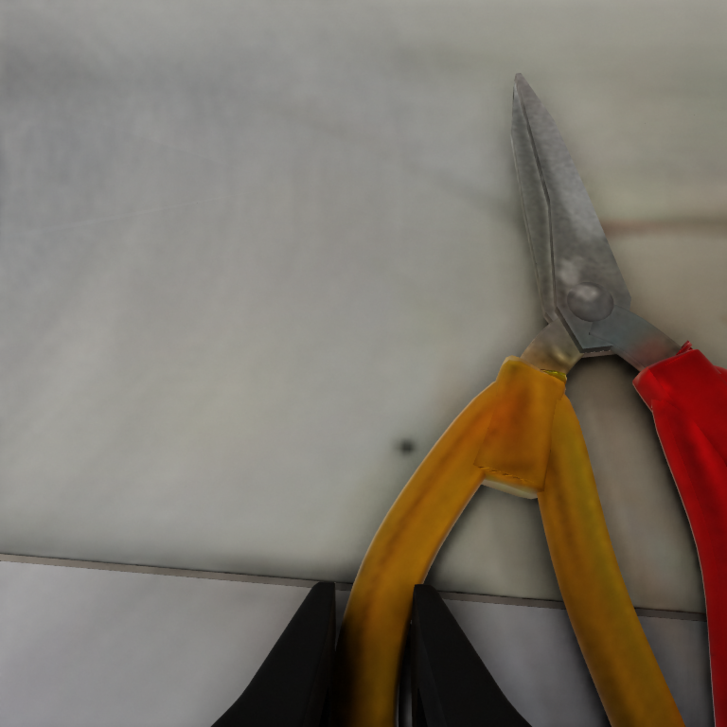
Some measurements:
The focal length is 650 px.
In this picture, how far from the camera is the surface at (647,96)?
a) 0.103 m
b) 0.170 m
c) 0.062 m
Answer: b) 0.170 m
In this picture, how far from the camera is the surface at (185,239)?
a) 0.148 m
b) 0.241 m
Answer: a) 0.148 m
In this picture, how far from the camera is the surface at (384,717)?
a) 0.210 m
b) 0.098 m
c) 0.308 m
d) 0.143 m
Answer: b) 0.098 m
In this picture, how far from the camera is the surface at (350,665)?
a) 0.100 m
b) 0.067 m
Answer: a) 0.100 m
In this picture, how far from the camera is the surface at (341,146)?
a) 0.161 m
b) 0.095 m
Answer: a) 0.161 m
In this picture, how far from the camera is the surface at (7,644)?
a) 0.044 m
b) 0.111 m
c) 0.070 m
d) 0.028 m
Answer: b) 0.111 m
